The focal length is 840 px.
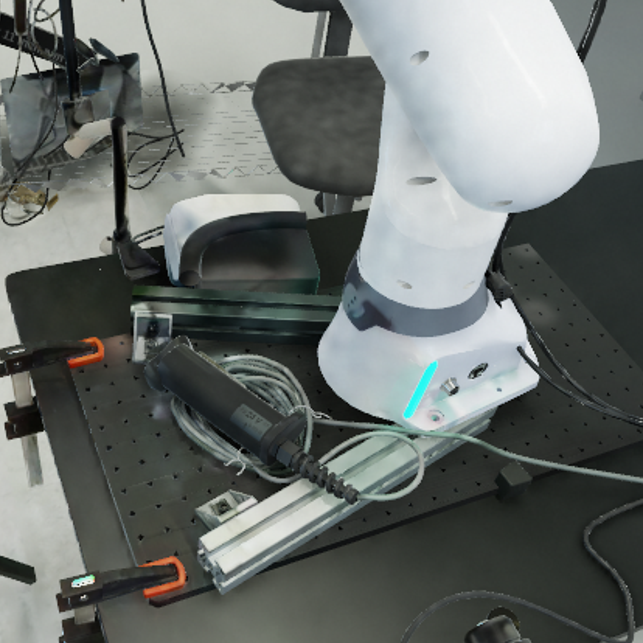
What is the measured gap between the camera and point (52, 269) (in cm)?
95.8

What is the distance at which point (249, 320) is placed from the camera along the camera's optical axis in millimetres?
887

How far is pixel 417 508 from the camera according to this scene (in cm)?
80.6

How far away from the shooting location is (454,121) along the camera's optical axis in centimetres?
54.1

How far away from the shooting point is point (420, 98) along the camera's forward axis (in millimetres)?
555

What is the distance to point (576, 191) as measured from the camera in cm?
122.1

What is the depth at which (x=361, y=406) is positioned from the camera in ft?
2.686

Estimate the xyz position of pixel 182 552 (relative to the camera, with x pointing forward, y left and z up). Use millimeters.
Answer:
(732, 123, -204)

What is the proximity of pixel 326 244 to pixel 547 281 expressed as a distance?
0.270 metres

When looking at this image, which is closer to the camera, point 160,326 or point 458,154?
point 458,154

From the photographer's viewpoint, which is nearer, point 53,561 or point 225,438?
point 225,438

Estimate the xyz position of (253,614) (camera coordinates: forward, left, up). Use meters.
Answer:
(0.719, 0.058, -0.252)

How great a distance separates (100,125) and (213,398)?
0.344 meters

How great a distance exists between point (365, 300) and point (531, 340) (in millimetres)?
308

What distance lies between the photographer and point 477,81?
0.529m

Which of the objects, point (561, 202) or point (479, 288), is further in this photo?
point (561, 202)

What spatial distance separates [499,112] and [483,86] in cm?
1.9
